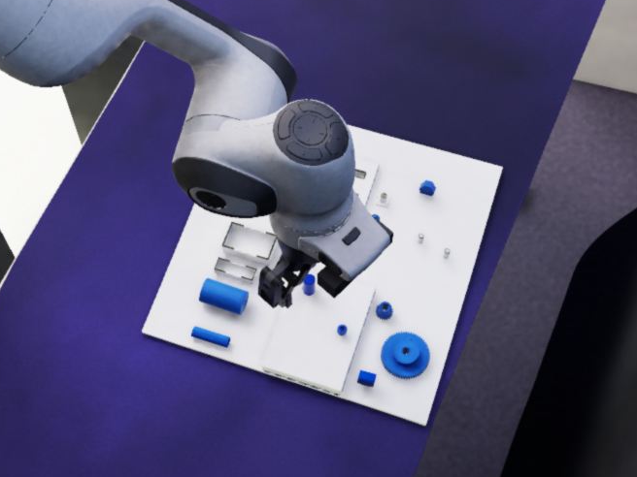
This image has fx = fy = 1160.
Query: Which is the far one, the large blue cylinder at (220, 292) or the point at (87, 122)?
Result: The point at (87, 122) sits farther back.
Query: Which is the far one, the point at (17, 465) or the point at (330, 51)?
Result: The point at (330, 51) sits farther back.
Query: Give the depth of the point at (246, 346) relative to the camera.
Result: 1.50 meters from the camera.
